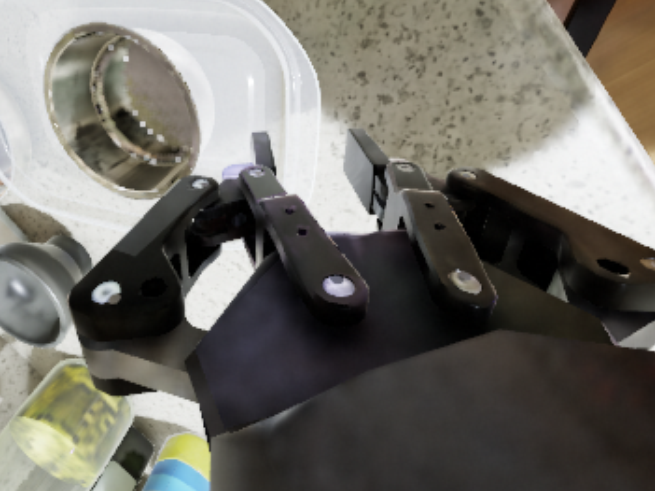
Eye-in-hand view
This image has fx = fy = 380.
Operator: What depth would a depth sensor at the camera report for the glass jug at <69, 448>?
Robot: 374 millimeters.
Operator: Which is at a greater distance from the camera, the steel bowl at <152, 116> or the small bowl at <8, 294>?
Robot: The small bowl.
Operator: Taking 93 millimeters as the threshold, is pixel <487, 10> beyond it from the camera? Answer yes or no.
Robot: Yes.
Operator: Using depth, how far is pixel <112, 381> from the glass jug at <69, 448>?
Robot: 392 millimeters.
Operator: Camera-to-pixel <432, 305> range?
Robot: 88 millimeters.
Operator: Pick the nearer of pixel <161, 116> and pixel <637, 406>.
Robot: Pixel <637, 406>.
